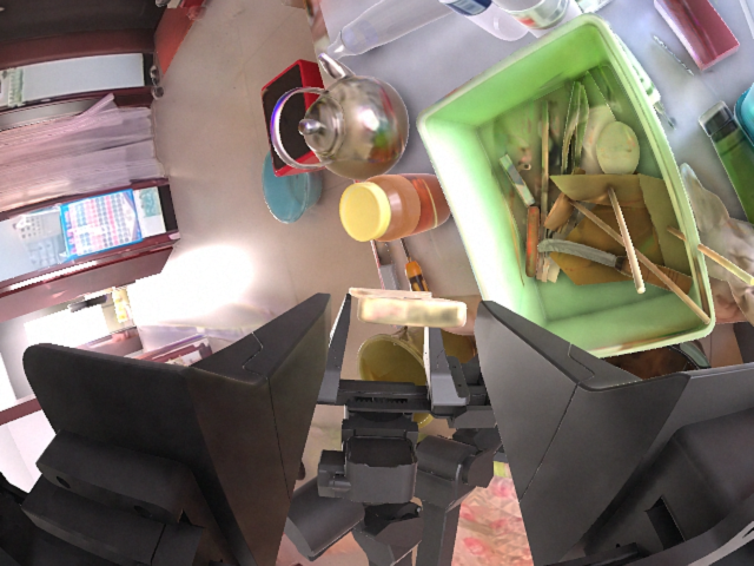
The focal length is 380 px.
Prompt: Can you tell me the distance from the gripper's fingers to the steel kettle located at (363, 155)? Answer in cm. Roughly is fine. Spell it out.
Response: Forty-five centimetres

Prompt: My fingers need to get to the point at (739, 122). Left or right, up or down, forward or back, by how much each? Answer in cm. Roughly is fine. Spell it out.
Response: Right thirty-six centimetres, up eleven centimetres, forward eighteen centimetres

Prompt: How far is the point at (555, 297) from my fingertips? Answer in cm. Roughly is fine. Spell it out.
Response: Forty-one centimetres

Prompt: TCP to the point at (514, 146), side/vertical/depth components? Answer in cm. Roughly is fine. Spell it out.
Response: Right seventeen centimetres, up three centimetres, forward thirty-seven centimetres

